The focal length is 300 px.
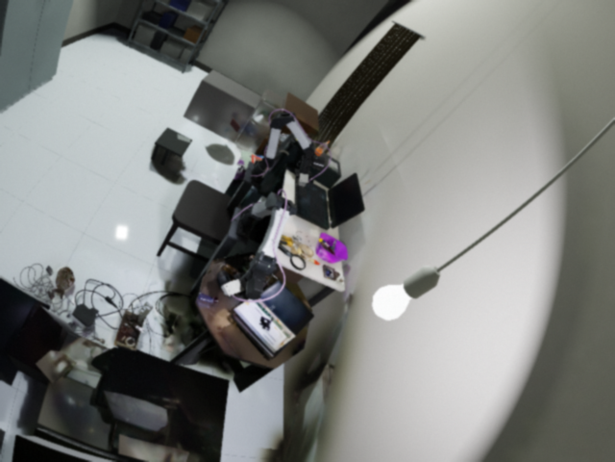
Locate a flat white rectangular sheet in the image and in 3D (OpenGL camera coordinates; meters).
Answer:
(279, 336), at (-0.125, -0.463, -1.284)

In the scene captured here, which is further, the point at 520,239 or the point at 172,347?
the point at 172,347

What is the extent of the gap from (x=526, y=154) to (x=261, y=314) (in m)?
1.37

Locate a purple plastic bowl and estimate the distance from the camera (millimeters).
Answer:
[339, 251], 1813 millimeters

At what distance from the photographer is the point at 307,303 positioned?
1611mm

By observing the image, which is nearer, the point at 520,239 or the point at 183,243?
the point at 520,239

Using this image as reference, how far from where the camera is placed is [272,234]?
3.601ft

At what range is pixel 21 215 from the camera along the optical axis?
55.08 inches

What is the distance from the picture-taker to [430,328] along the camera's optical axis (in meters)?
1.18

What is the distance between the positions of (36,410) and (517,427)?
2.08 metres

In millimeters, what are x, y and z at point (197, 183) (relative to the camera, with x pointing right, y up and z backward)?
(-760, 328, -1995)

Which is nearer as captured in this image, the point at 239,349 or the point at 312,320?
the point at 239,349

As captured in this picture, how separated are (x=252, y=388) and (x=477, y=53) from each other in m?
2.61

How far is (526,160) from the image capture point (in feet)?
3.42

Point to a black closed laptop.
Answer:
[295, 308]

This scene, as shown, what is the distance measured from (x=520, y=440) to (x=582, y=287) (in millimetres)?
531

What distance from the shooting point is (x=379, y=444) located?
1099mm

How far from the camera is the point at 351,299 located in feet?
5.66

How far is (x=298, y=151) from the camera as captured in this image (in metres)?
2.07

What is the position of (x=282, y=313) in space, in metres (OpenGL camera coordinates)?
(-0.119, -0.385, -1.391)
